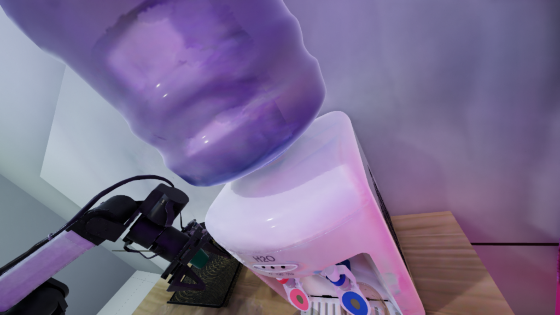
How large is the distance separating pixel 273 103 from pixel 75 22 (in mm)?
153

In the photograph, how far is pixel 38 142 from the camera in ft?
3.489

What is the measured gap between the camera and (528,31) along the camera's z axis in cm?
24.0

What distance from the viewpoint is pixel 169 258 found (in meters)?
0.353

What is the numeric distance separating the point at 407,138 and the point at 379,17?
9.37 inches

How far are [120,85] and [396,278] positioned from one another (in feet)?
1.283

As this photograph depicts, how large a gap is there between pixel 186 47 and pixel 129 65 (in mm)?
49

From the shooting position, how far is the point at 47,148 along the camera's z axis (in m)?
1.063

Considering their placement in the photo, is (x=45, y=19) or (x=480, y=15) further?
(x=480, y=15)

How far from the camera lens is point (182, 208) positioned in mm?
365

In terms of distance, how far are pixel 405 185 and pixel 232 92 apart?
474 millimetres

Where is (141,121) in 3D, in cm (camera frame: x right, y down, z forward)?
(-12.9, -3.4, 15.6)

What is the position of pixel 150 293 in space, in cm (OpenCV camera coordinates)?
(-61.6, 64.4, 79.5)

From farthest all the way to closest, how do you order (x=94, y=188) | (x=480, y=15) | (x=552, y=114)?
(x=94, y=188), (x=552, y=114), (x=480, y=15)

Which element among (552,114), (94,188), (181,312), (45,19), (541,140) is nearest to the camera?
(45,19)

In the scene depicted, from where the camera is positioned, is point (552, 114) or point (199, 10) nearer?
point (199, 10)

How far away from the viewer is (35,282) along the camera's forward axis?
1.000ft

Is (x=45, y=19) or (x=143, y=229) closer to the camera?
(x=45, y=19)

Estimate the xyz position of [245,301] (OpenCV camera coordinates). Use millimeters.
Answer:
(-104, 439, 511)

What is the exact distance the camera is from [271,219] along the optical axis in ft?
0.637

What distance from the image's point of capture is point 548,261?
1.362ft

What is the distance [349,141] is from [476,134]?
28.8 cm

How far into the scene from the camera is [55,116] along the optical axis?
2.657 feet
